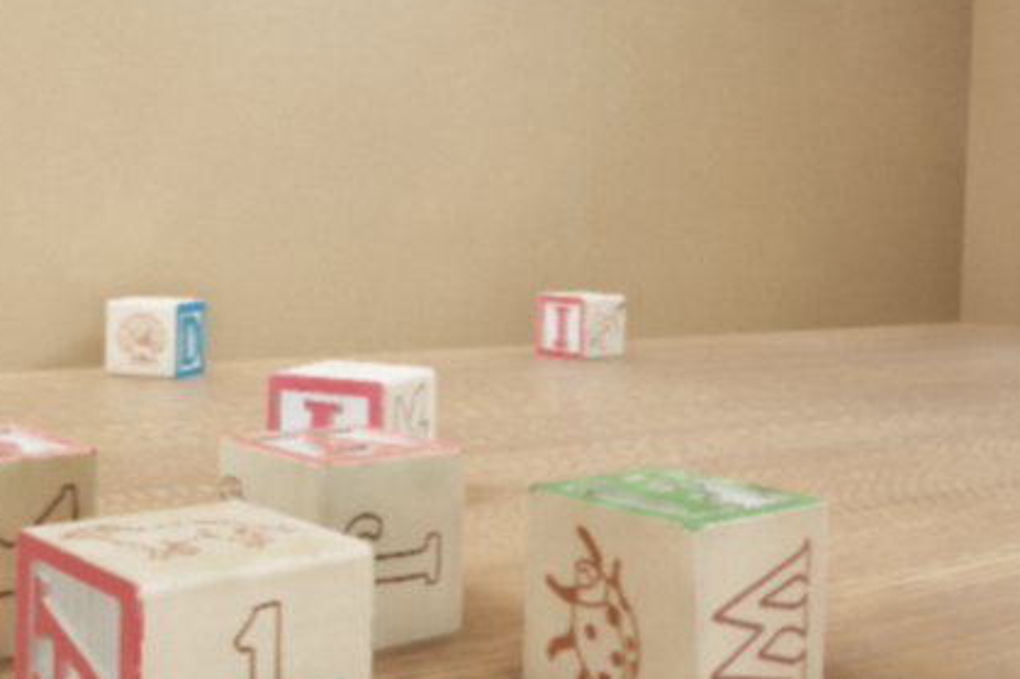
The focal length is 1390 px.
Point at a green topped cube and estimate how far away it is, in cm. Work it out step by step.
Location: (639, 653)
Edge pixels: (526, 612), (824, 621)
Size in the image = √((824 − 526)² + (621 − 612)²) = 298 px
Real size ≈ 4.0 cm
Depth = focal length × real size / size in the image = 1390 × 4.0 / 298 = 18.7 cm
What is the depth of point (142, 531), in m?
0.161
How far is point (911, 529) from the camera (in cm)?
30.9
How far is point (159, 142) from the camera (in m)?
0.596
